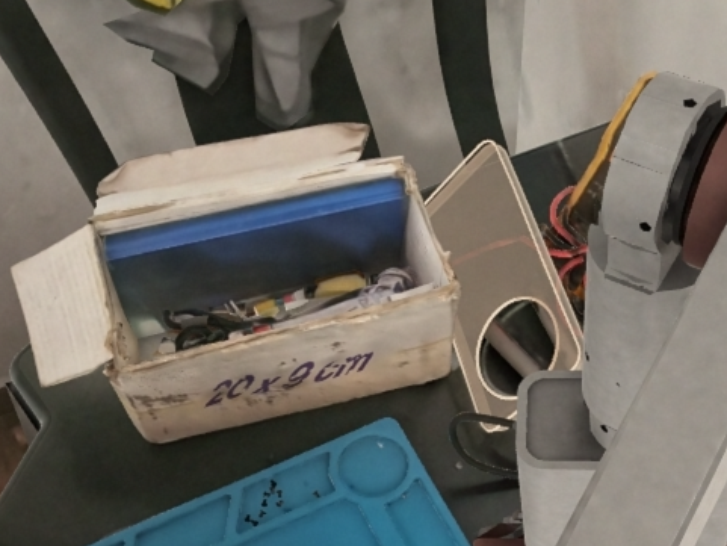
Question: check: width of the white cardboard box near (325, 371) < 40cm?
Answer: Yes.

